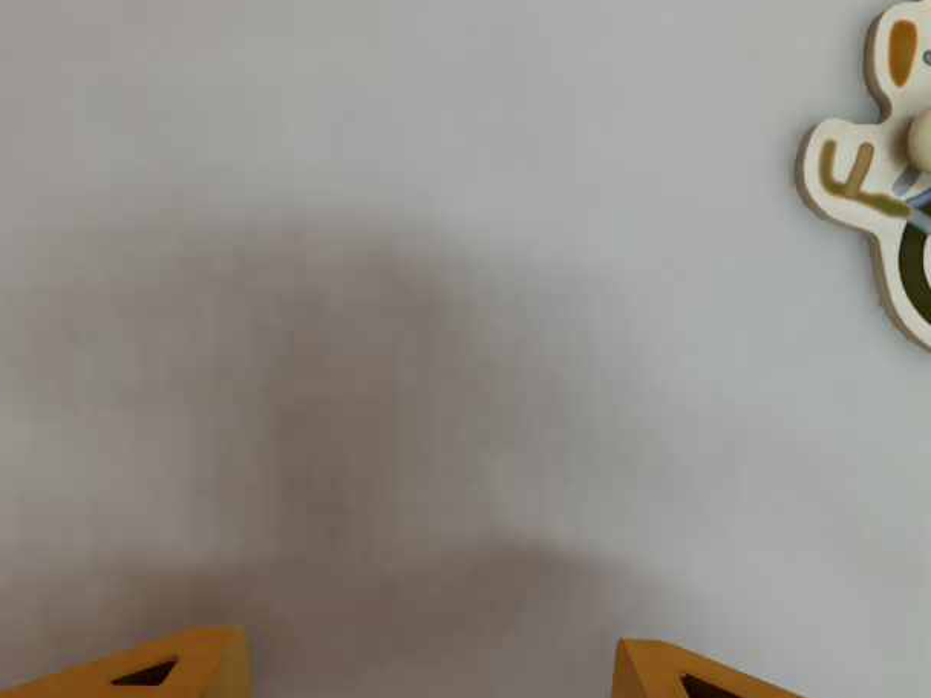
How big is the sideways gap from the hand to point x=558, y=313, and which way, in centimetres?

1.8 centimetres right.

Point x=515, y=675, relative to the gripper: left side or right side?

Right.

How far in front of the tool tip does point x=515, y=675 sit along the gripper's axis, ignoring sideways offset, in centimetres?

3.3 centimetres.

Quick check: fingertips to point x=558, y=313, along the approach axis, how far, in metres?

0.056 metres.

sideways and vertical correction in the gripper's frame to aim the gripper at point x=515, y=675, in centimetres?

1.2 centimetres right, then 3.7 centimetres down.

